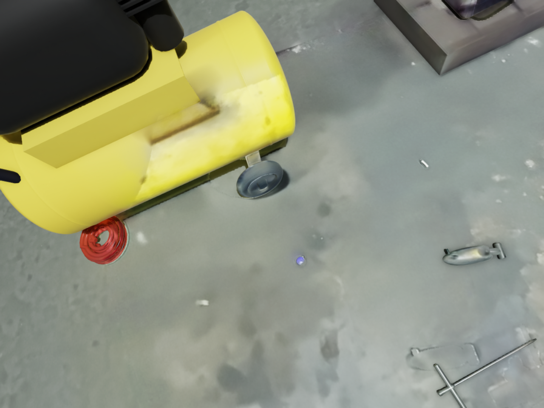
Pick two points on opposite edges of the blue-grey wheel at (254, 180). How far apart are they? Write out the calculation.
Physical size: about 11.0 cm
Edges: (237, 189), (281, 167)
Size in pixels = sqrt((281 - 237)^2 + (189 - 167)^2) = 49 px
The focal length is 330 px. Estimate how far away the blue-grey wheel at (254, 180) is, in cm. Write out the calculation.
Depth = focal length * physical size / size in pixels = 330 * 11.0 / 49 = 74.1 cm
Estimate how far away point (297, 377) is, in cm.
66.8
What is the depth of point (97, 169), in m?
0.577
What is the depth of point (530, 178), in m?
0.685
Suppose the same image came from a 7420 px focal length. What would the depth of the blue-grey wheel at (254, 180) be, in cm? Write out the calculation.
Depth = focal length * physical size / size in pixels = 7420 * 11.0 / 49 = 1665.7 cm
